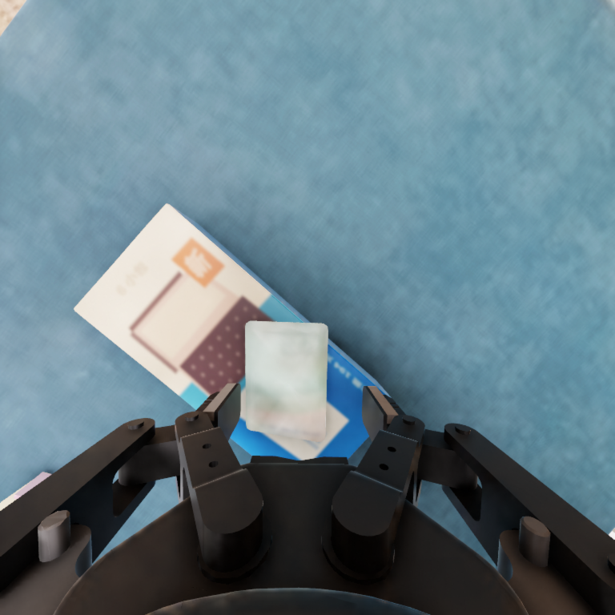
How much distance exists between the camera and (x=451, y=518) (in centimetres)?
23.3

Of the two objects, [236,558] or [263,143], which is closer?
[236,558]

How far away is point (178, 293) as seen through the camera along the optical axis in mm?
164

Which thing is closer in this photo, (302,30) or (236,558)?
(236,558)

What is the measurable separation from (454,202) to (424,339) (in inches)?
4.85

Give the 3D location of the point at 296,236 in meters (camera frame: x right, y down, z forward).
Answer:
(-0.009, -0.062, 0.212)

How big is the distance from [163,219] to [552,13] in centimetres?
36.2

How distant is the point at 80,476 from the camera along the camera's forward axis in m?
0.067

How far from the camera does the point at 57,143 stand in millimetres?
201

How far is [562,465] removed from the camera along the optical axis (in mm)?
234

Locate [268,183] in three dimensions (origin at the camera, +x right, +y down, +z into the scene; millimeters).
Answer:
(-33, -106, 208)

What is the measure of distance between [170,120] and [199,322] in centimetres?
17.4

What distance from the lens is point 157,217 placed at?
0.525 feet

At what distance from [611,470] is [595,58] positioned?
37.7 centimetres

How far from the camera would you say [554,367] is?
22.7 centimetres

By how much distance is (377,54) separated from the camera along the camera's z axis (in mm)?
205

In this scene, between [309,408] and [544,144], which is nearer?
[309,408]
